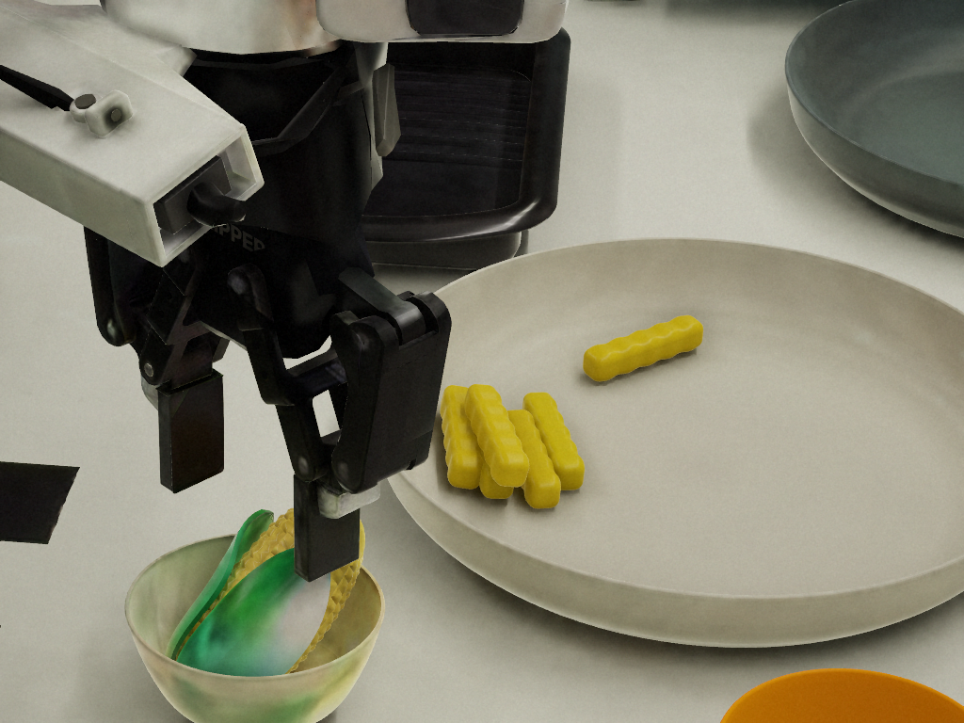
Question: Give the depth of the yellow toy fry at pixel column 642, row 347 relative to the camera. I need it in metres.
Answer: 1.002

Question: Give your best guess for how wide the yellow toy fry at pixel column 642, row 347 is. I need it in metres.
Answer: 0.014

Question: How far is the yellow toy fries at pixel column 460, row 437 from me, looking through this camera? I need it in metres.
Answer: 0.934

